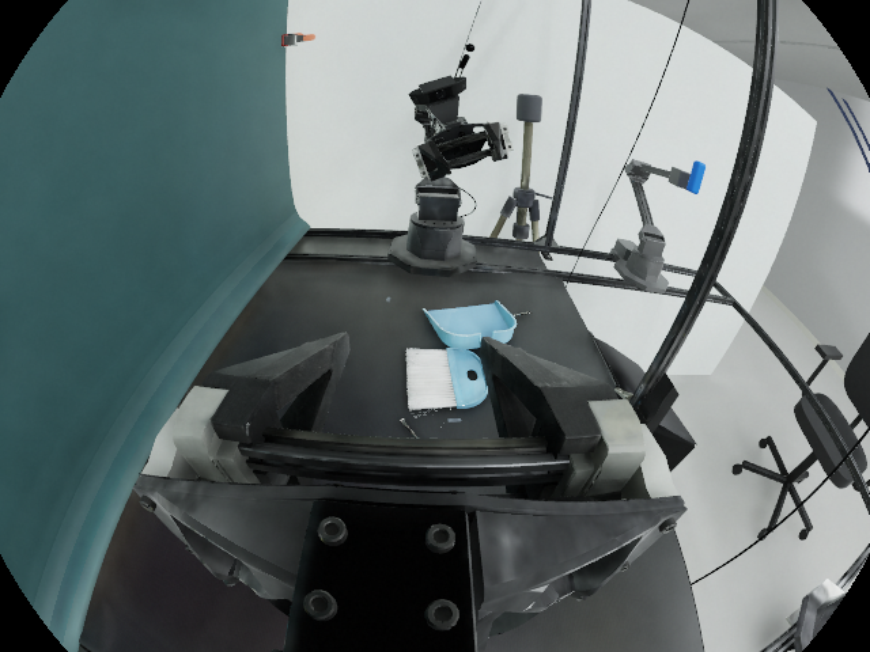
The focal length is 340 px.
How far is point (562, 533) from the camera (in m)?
0.05
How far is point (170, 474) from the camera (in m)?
0.07
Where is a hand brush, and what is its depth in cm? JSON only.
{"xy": [445, 372], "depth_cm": 51.0}
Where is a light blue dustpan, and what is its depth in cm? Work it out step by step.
Pixel: (458, 325)
Edge pixels: (435, 330), (516, 321)
Apparent size = √((516 − 435)² + (330 − 321)²) = 81 px
Physical size ≈ 14.9 cm
Depth = focal length × physical size / apparent size = 340 × 14.9 / 81 = 62.5 cm
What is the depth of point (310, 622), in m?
0.03
